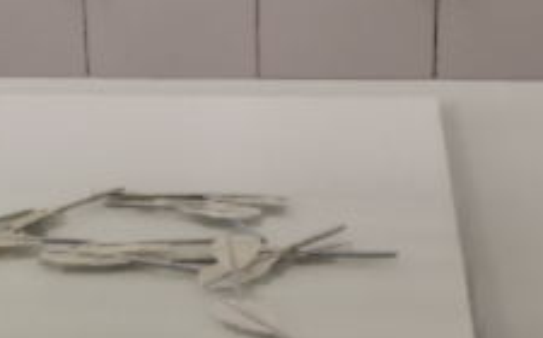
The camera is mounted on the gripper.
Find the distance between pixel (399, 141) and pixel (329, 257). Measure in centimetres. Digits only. 20.7
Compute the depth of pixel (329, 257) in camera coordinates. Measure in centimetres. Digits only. 46.8
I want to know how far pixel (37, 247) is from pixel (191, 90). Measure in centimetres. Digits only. 37.4
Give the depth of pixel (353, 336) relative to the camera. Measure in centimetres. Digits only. 38.7
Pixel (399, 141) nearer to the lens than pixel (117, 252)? No.
